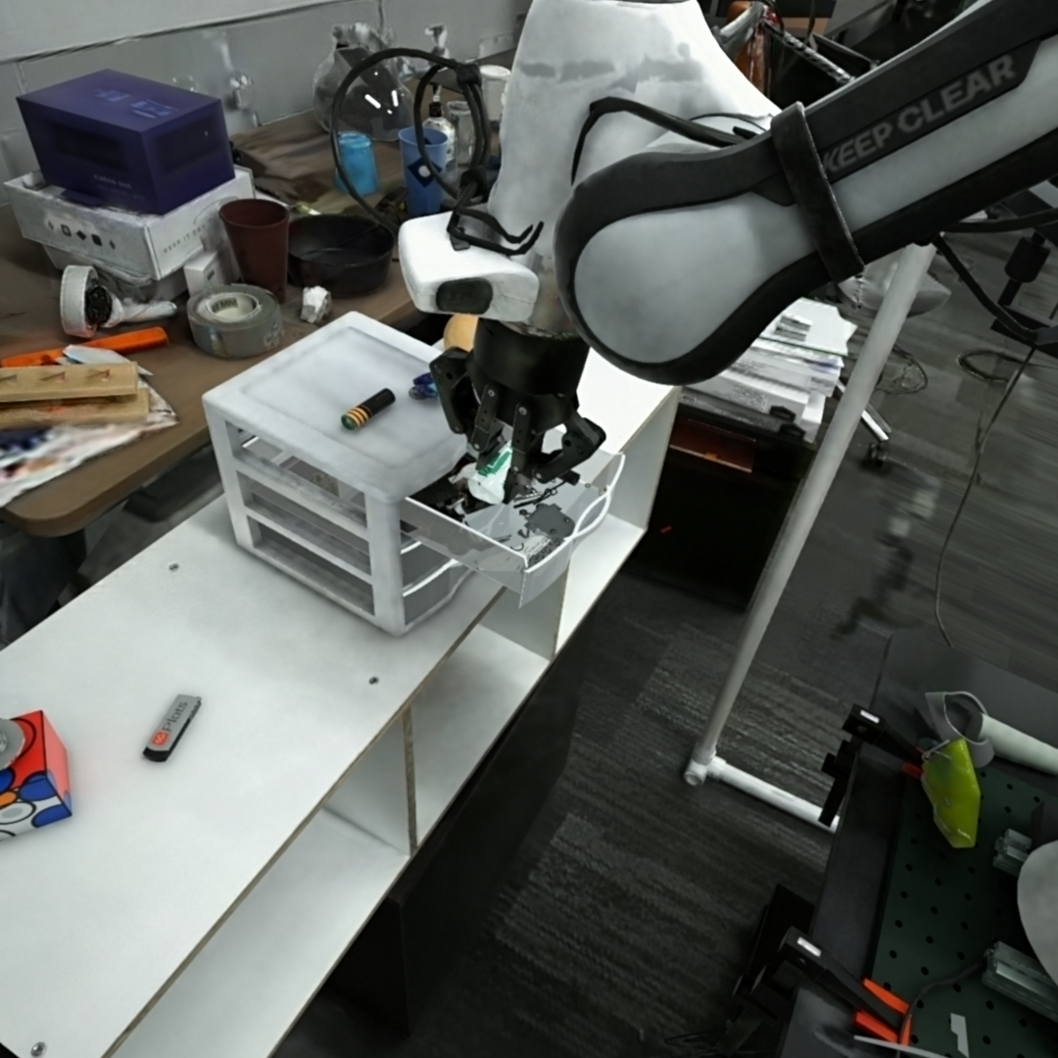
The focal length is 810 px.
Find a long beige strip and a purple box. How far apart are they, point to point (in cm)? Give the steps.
Long beige strip: pixel (104, 384), depth: about 94.6 cm
Purple box: pixel (138, 138), depth: about 98.4 cm
Offset in the image plane: about 30.5 cm
Depth offset = 98.4 - 94.6 = 3.8 cm
Total distance = sqrt(offset in the image plane^2 + depth offset^2) = sqrt(30.5^2 + 3.8^2) = 30.7 cm
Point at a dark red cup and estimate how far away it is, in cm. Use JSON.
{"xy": [265, 263], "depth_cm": 113.4}
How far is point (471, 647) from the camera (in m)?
1.084
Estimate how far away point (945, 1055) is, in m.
0.591
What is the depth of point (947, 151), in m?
0.279
